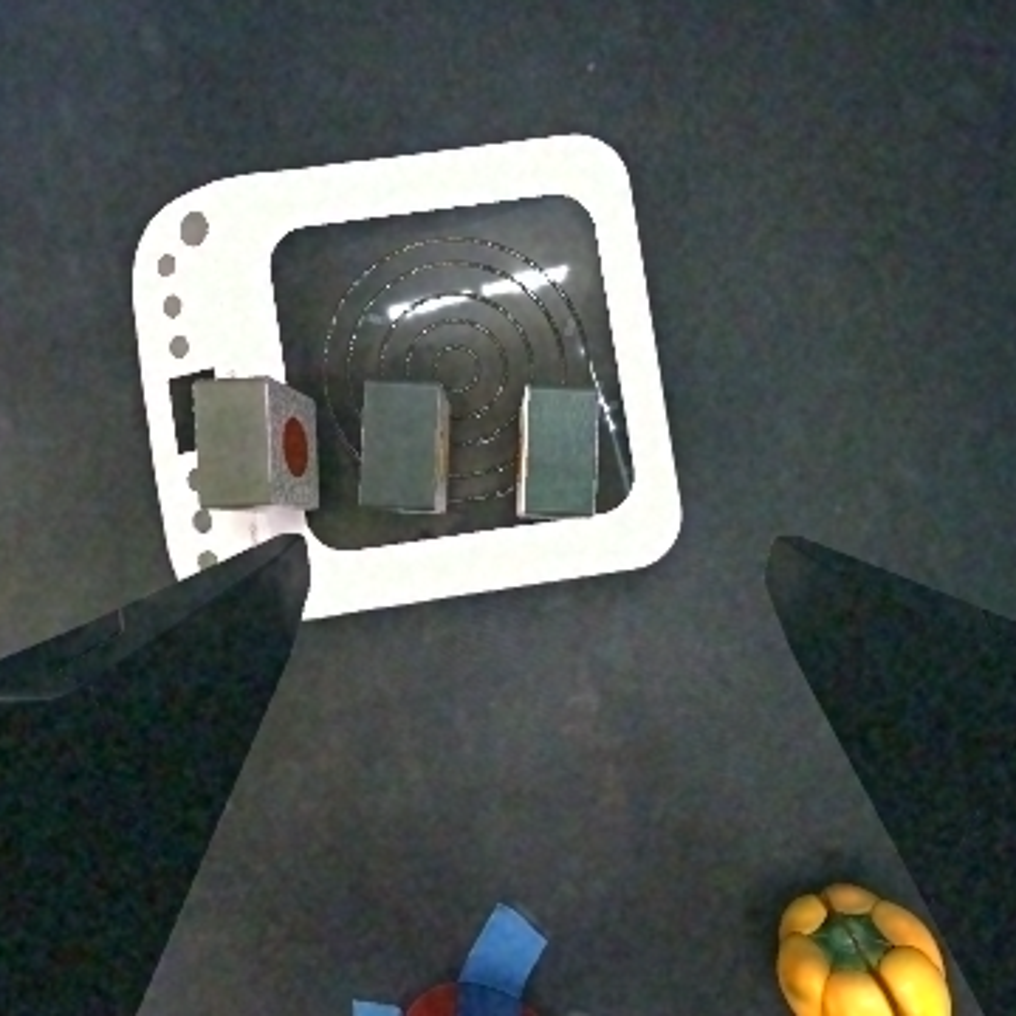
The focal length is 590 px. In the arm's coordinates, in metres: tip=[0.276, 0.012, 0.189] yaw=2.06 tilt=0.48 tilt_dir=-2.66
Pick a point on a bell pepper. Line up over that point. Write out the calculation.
Bell pepper: pixel (811, 935)
Going straight down, the gripper lands at: (521, 545)
Error right in the picture ≈ 0.104 m
Error up in the picture ≈ -0.139 m
Picture right, in the arm's axes = (cos(yaw), sin(yaw)) = (cos(2.06), sin(2.06)) = (-0.470, 0.883)
Picture up, in the arm's axes = (-sin(yaw), cos(yaw)) = (-0.883, -0.470)
Move = error right × picture right + error up × picture up = 0.104 × (-0.470, 0.883) + (-0.139) × (-0.883, -0.470) = (0.074, 0.157) m
New position = tip + move = (0.276, 0.012) + (0.074, 0.157) = (0.350, 0.169) m
Length of the move = √(0.074² + 0.157²) = 0.174 m
Lined up to begin with (within 0.02 m)? 0.174 ≥ 0.02, so no
